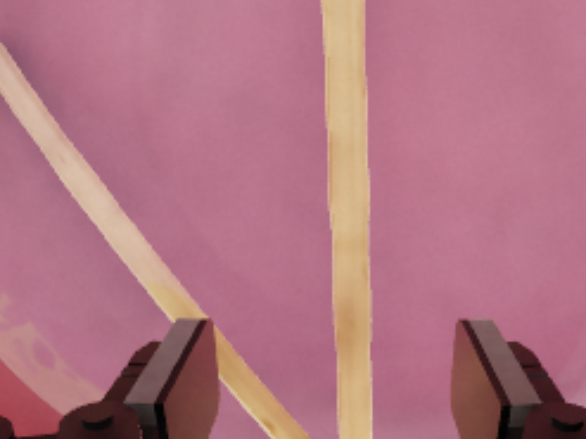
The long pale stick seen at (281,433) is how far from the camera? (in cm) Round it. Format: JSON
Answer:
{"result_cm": 20}
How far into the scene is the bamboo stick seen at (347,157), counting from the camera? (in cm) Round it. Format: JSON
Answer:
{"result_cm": 15}
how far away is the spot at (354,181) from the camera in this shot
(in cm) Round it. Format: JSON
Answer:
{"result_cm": 15}
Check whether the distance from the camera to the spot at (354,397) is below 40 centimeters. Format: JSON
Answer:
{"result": true}
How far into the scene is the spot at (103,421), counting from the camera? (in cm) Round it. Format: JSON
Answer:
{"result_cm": 8}
